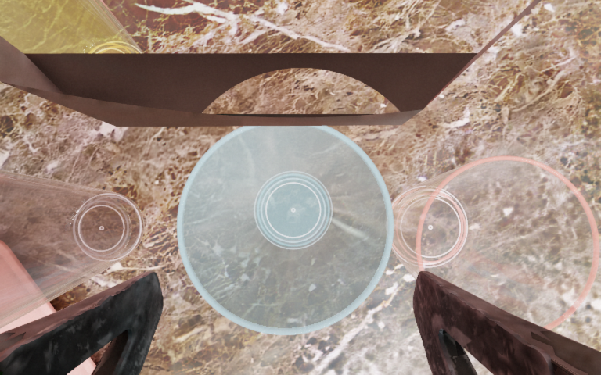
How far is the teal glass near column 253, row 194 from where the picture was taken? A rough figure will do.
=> 19 cm.
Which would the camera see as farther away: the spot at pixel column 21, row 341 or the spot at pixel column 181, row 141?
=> The spot at pixel column 181, row 141.
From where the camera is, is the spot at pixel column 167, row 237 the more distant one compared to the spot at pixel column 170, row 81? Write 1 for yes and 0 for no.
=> 1
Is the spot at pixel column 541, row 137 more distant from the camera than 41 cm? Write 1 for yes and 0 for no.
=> 0
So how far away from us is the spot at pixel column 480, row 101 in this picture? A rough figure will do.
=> 22 cm.
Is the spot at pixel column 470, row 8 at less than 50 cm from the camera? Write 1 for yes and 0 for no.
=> 1
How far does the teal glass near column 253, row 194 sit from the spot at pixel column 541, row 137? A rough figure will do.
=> 22 cm.
